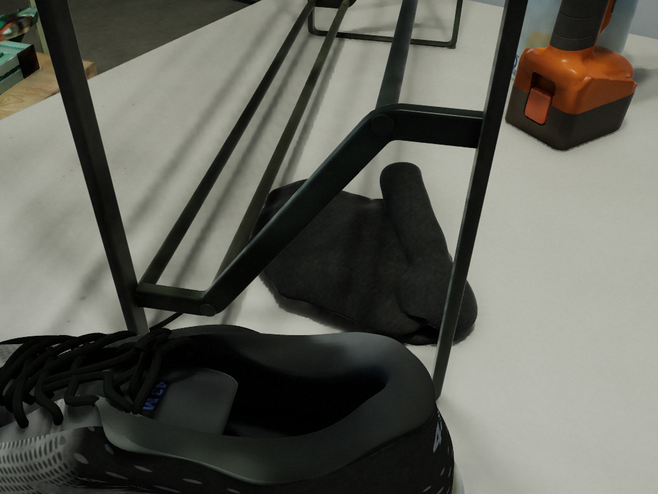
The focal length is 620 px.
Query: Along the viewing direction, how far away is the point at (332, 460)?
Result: 21.7 centimeters.
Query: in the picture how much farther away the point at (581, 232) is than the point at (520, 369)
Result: 10.2 centimeters.
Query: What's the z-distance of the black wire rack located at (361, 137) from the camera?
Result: 25.1 centimeters.
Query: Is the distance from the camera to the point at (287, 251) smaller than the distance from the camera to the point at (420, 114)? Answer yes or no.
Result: No.
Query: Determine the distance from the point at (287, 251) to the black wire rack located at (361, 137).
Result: 16.6 centimeters.
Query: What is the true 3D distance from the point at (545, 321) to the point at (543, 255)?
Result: 6.8 centimeters.
